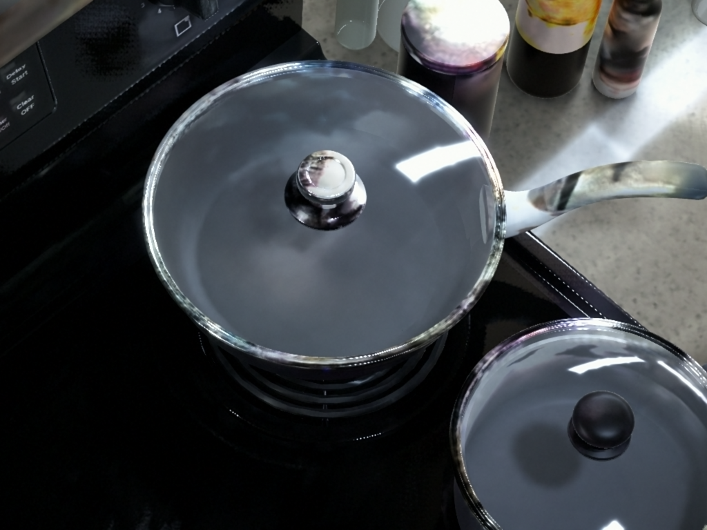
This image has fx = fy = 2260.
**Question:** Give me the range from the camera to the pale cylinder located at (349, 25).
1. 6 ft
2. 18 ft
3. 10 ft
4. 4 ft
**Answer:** 1. 6 ft

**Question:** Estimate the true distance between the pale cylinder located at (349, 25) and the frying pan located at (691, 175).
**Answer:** 1 ft

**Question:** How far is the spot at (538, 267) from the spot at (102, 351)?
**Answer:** 1 ft

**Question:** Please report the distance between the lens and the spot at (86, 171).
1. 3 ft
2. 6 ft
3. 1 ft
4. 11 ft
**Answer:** 2. 6 ft

